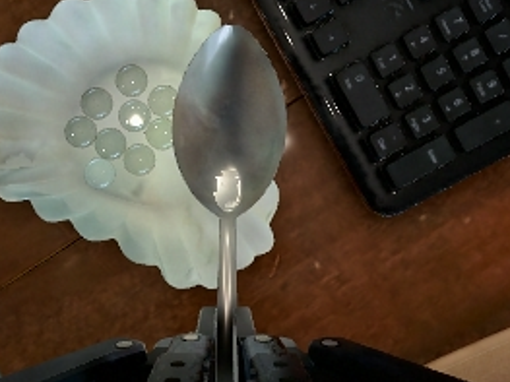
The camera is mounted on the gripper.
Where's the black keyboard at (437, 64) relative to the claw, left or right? right
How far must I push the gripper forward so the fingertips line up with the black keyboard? ~3 inches
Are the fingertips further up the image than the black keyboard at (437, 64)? no
